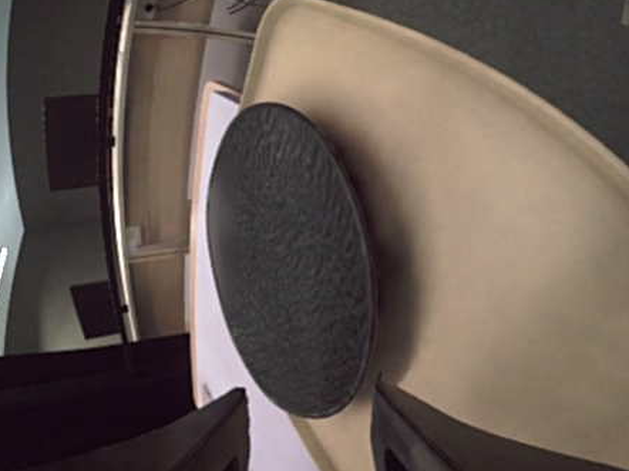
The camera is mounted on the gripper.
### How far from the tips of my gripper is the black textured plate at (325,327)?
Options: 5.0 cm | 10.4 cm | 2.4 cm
10.4 cm

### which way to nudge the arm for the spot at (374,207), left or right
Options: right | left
right

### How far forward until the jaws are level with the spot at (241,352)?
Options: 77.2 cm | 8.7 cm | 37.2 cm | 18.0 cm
18.0 cm

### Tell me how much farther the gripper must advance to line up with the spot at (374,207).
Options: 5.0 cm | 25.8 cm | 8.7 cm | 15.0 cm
8.7 cm

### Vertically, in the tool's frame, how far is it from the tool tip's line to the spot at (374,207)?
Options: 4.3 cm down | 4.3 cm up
4.3 cm up

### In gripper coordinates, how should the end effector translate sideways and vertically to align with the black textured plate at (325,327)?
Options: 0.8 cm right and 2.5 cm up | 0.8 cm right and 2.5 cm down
0.8 cm right and 2.5 cm down

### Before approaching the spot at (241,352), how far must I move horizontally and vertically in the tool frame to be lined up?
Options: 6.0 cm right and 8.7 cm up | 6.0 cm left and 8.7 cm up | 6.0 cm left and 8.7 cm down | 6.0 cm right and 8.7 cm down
6.0 cm left and 8.7 cm down

